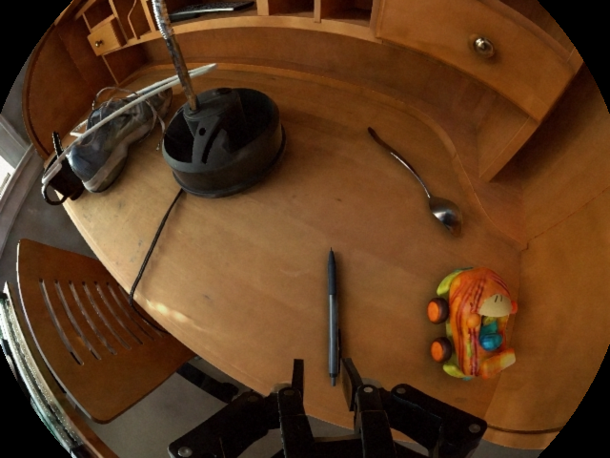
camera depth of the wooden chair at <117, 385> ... 7.4 inches
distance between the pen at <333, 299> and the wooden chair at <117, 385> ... 13.4 inches
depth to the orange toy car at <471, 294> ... 6.4 inches
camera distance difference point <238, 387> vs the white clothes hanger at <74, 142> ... 21.9 inches
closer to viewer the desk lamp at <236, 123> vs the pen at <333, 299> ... the pen
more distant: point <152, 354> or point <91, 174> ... point <152, 354>
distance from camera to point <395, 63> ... 11.5 inches
